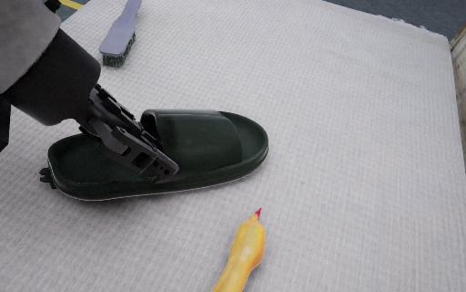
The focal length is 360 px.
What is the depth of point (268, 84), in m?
0.61
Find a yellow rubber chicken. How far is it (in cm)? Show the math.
Location: (252, 230)
Edge pixels: (230, 247), (261, 260)
Span in pixels = sqrt((261 - 230)^2 + (260 - 247)^2) = 34 px
True span ≈ 3.5 cm
Distance = focal length * true span / span in pixels = 360 * 3.5 / 34 = 37.1 cm
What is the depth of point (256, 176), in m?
0.48
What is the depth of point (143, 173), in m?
0.44
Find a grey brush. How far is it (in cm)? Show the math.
Location: (125, 30)
Edge pixels: (111, 27), (135, 39)
Span in pixels = sqrt((135 - 111)^2 + (39 - 27)^2) = 27 px
True span ≈ 4.6 cm
Distance = focal length * true span / span in pixels = 360 * 4.6 / 27 = 61.3 cm
